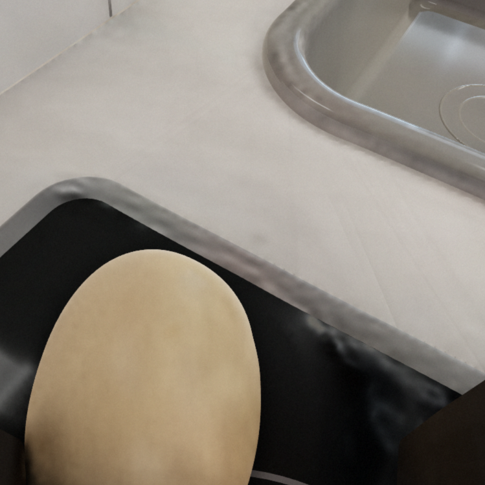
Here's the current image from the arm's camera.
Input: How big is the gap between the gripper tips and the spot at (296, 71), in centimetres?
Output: 11.8 centimetres
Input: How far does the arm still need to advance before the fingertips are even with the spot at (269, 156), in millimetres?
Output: 81 millimetres
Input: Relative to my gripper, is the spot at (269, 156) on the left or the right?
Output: right
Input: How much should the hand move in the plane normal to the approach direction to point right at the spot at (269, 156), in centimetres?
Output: right 1.1 centimetres, up 3.5 centimetres
